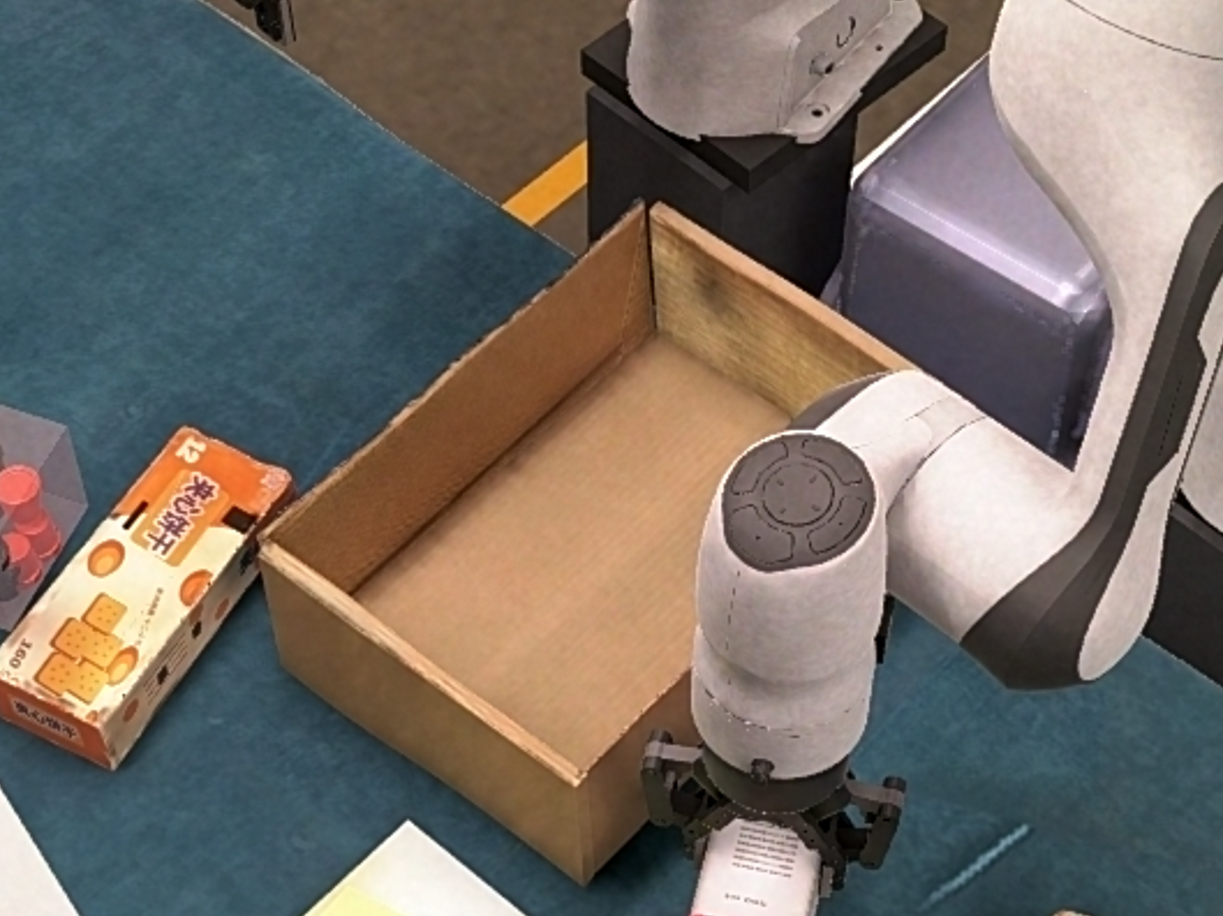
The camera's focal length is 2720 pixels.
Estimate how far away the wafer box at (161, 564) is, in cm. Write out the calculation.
True span ≈ 22.4 cm
Edge pixels: (37, 735), (243, 453)
Apparent span = √((243 - 37)² + (735 - 453)²) = 349 px
Distance from the camera = focal length × true span / apparent span = 2720 × 22.4 / 349 = 174.6 cm
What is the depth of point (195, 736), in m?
1.681
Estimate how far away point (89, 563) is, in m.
1.698
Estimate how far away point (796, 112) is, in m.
1.920
